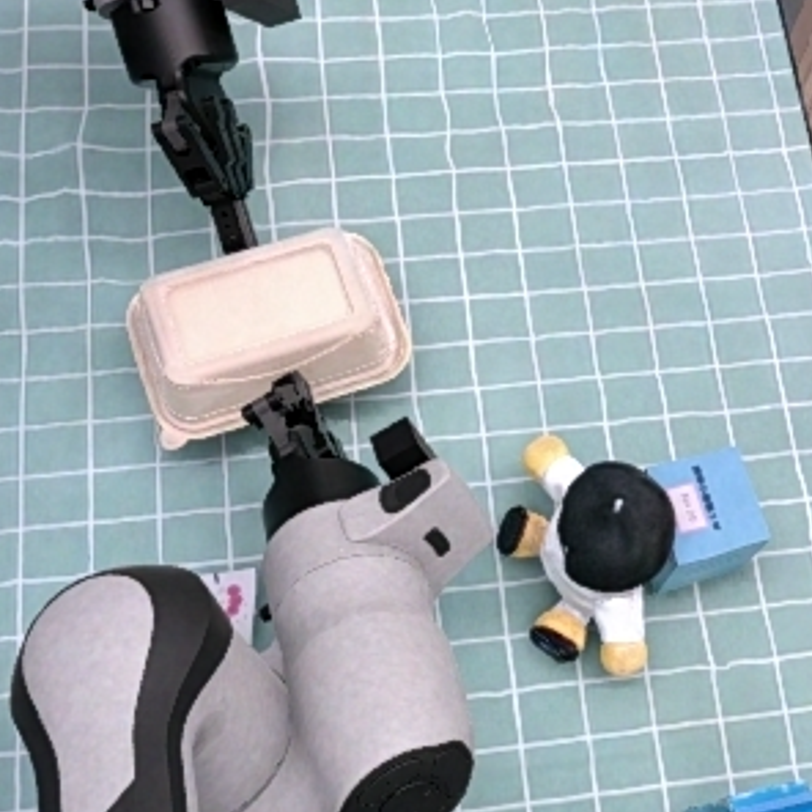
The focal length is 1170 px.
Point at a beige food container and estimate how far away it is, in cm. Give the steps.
Pixel: (204, 363)
Endpoints: (145, 363), (383, 289)
Span in pixels = sqrt((383 - 145)^2 + (363 - 289)^2) = 249 px
True span: about 17.2 cm
Depth = focal length * true span / span in pixels = 1170 * 17.2 / 249 = 80.8 cm
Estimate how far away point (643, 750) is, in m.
0.82
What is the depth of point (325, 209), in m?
0.94
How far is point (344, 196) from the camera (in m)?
0.95
